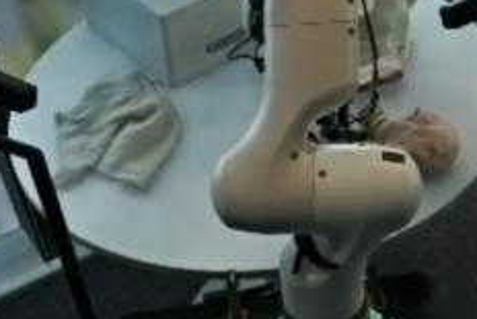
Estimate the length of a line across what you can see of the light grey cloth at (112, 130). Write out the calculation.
Real size ≈ 25.2 cm
Opposite edges: (57, 129), (182, 133)
Apparent size = √((182 - 57)² + (133 - 129)²) = 125 px
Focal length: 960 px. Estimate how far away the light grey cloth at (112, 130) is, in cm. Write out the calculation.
Depth = focal length · real size / apparent size = 960 · 25.2 / 125 = 193.5 cm
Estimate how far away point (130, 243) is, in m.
1.647
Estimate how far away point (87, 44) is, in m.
2.101
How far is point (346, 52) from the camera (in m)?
1.086
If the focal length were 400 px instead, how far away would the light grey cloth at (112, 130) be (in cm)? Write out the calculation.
Depth = focal length · real size / apparent size = 400 · 25.2 / 125 = 80.6 cm
